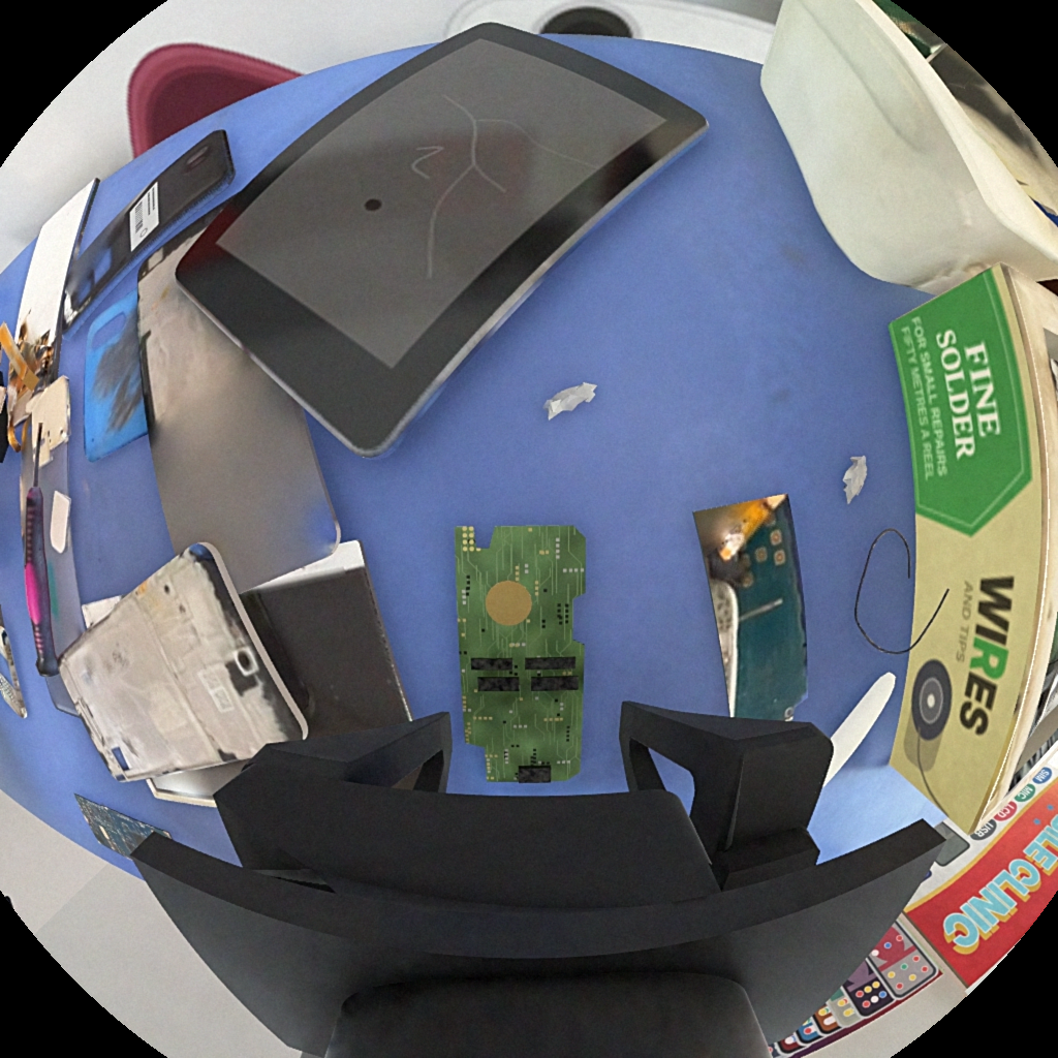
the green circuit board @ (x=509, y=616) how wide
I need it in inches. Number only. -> 1.7
